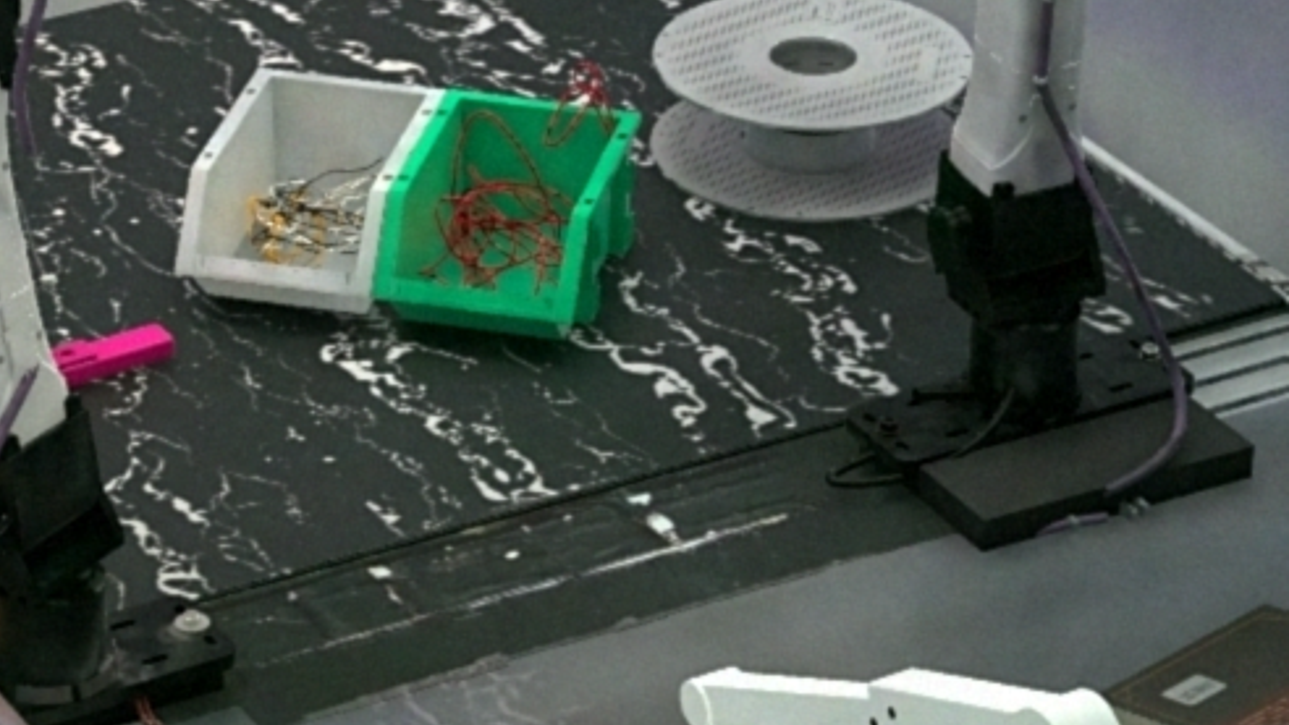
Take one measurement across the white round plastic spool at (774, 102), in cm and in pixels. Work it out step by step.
True size ≈ 15.7 cm
Edges: (681, 100), (937, 108)
Size in pixels = √((937 - 681)² + (108 - 100)²) = 256 px
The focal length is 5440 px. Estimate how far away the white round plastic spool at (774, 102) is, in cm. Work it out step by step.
Depth = focal length · true size / size in pixels = 5440 · 15.7 / 256 = 333.6 cm
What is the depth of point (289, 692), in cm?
290.1
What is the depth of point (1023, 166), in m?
3.02
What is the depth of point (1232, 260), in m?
3.31
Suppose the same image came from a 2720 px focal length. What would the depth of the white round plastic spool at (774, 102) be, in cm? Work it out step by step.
Depth = focal length · true size / size in pixels = 2720 · 15.7 / 256 = 166.8 cm
